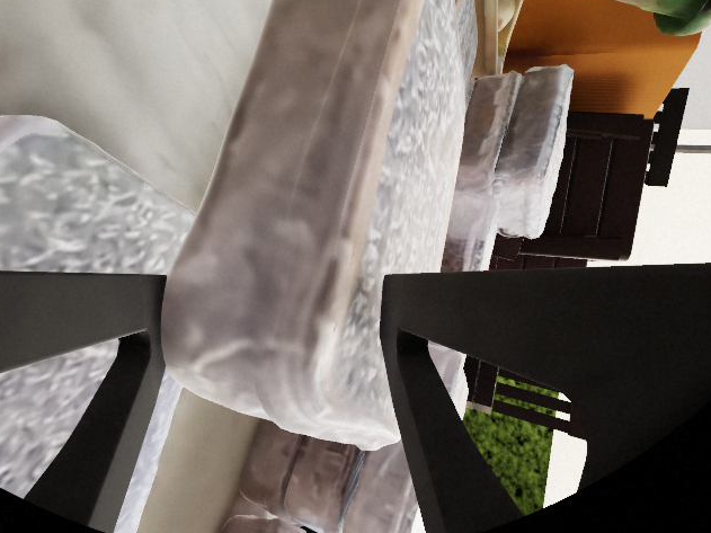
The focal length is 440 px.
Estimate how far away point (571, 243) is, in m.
1.13
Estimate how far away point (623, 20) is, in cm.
101.5
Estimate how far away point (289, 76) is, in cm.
10.1
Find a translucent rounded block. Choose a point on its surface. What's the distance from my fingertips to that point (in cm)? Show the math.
Where the fingertips would meet: pixel (276, 305), depth ≈ 9.3 cm
Translucent rounded block: pixel (525, 201), depth ≈ 38.0 cm
Forward = object depth - fingertip depth = 38.0 - 9.3 = 28.7 cm
Right of the fingertips ≈ 20.6 cm
Down from the fingertips ≈ -6.2 cm
Distance = √(forward² + right² + down²) = √(28.7² + 20.6² + (-6.2)²) = 35.9 cm
